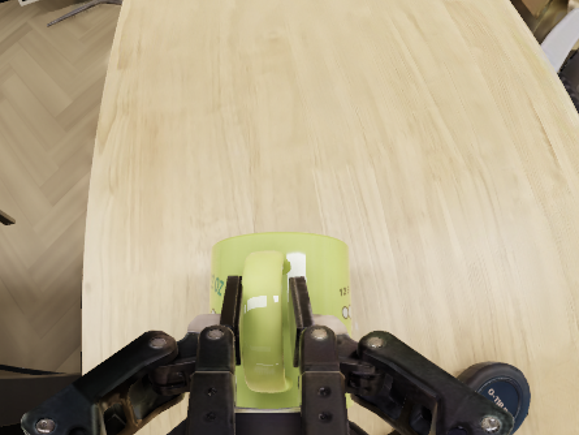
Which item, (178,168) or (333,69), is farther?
(333,69)

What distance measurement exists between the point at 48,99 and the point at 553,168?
55.63 inches

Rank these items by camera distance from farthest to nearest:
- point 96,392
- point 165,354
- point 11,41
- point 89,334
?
point 11,41 → point 89,334 → point 165,354 → point 96,392

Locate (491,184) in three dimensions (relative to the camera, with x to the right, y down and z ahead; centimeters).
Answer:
(18.0, -2.4, 31.2)

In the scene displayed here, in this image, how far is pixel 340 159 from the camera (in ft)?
1.034

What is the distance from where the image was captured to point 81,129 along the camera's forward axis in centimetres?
108.7

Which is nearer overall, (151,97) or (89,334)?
(89,334)

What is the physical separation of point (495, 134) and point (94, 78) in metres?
1.271

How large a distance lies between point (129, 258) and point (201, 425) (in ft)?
0.721

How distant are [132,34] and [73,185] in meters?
0.817

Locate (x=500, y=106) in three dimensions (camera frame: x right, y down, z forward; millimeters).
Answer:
(217, -106, 344)

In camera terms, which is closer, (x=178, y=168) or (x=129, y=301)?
(x=129, y=301)

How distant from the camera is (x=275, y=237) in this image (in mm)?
201

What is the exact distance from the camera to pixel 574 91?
0.568m

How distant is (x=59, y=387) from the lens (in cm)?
60.0

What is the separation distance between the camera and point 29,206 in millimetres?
988

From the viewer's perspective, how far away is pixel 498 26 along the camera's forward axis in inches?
15.30

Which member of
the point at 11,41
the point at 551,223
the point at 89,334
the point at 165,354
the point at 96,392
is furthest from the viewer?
the point at 11,41

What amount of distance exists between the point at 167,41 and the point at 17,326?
0.949m

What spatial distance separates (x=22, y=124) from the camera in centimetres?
108.6

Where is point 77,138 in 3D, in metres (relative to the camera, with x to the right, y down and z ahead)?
(-0.670, -0.232, 1.075)

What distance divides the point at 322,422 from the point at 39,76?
153.2 centimetres

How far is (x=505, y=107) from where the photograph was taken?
0.343 meters
